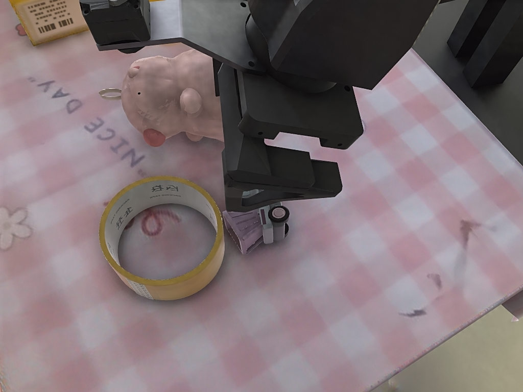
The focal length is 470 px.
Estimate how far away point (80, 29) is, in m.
0.458
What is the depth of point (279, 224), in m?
0.339
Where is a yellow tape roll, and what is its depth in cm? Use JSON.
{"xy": [190, 283], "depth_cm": 32.2}
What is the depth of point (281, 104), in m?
0.226
